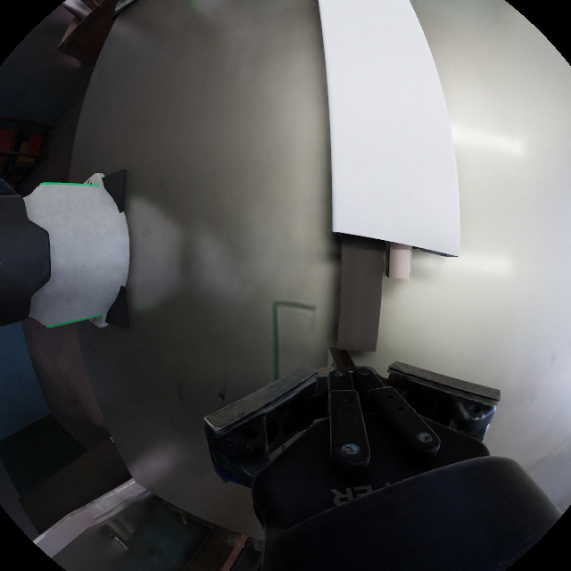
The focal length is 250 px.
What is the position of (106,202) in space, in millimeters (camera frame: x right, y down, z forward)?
(-184, -85, 199)

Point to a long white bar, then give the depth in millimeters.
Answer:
(381, 94), 111 millimeters

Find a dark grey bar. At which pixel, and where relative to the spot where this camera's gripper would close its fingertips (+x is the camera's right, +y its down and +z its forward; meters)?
[362, 336], offset (0.013, -0.019, -0.017)

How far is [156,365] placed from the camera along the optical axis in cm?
22.8

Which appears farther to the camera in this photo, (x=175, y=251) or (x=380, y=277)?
(x=175, y=251)

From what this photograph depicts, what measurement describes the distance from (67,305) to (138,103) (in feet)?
0.75

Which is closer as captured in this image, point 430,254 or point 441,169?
point 441,169

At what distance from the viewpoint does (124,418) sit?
0.915 ft

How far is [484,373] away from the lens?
0.14m

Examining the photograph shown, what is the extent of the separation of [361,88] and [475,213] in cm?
10.8

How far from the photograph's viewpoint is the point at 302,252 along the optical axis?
6.52 inches

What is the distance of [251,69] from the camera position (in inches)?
6.00

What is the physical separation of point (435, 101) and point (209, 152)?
0.17 metres

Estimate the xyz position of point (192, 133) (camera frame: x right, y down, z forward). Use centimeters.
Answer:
(-8.1, -13.2, 17.6)

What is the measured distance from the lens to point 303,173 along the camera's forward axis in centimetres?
15.7

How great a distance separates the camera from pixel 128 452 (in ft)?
1.00

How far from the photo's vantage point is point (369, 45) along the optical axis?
0.10 m

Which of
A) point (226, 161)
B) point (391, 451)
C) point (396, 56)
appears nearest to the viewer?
point (391, 451)

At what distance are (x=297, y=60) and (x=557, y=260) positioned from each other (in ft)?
0.85
